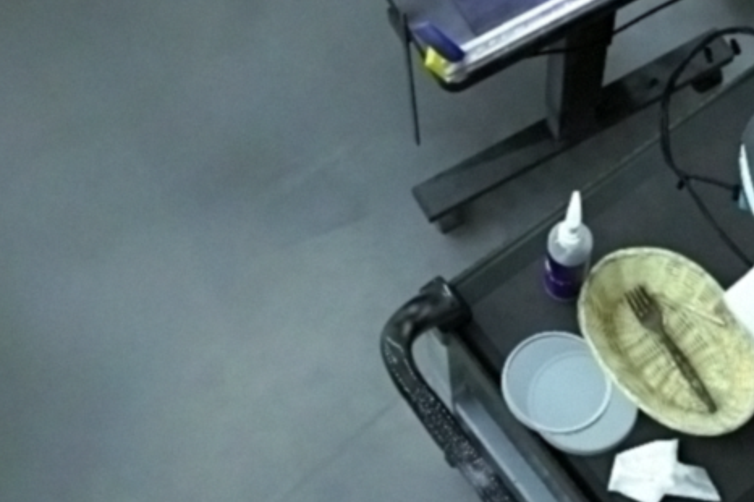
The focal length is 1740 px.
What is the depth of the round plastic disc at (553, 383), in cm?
196.3
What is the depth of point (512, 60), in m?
2.05
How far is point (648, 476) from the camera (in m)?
1.89
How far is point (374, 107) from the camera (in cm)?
286.9
